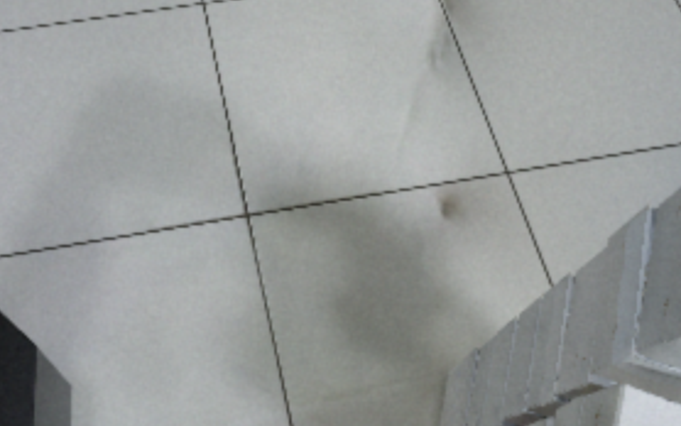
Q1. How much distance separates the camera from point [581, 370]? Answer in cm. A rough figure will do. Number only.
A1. 61

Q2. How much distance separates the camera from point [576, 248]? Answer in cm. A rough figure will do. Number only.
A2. 118

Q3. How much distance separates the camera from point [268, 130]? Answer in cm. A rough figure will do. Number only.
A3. 119

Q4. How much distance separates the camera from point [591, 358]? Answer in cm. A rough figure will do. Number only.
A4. 60

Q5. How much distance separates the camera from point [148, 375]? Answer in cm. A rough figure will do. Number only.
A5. 102

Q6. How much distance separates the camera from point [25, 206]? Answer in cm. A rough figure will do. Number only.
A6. 108

